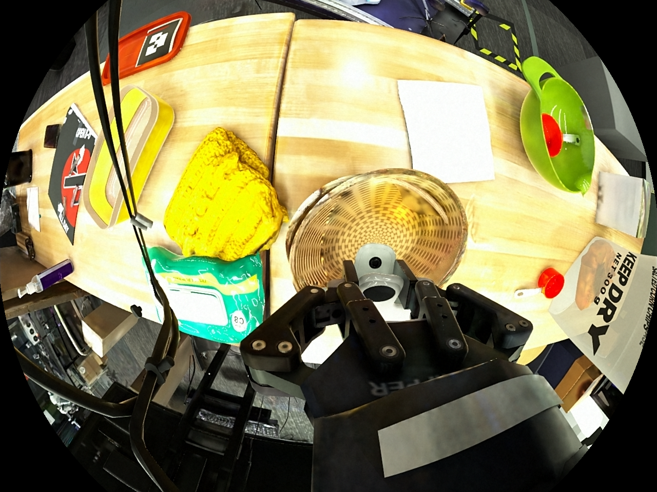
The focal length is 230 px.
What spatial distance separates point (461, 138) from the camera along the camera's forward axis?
0.883ft

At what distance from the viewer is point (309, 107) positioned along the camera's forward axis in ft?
0.880

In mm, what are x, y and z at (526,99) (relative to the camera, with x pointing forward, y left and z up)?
(198, -298, 221)

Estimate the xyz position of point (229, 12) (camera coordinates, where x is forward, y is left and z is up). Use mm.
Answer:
(854, 683, 1611)

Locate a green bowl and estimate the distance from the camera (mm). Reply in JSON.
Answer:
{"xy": [559, 173], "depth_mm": 246}

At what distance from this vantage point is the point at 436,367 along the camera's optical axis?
6.7 cm

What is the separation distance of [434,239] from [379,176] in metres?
0.116

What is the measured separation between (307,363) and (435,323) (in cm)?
146.3

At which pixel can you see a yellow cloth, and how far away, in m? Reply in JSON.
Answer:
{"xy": [231, 218], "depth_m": 0.285}

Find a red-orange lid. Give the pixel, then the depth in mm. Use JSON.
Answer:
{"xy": [163, 47], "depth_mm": 214}

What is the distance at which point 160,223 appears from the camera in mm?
319

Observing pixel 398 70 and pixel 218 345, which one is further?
pixel 218 345

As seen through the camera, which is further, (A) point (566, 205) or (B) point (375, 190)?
(A) point (566, 205)

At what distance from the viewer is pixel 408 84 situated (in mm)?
249

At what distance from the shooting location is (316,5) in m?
0.328

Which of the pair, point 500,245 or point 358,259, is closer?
point 358,259

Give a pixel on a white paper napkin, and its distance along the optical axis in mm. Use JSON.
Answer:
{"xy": [438, 117], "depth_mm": 263}

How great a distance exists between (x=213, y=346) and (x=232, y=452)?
84.3cm

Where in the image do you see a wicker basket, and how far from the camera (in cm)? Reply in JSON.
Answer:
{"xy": [425, 206], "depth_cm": 26.2}

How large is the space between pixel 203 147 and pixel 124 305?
0.450 metres

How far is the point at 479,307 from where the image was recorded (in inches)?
3.91

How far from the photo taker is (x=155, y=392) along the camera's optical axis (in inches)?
2.36
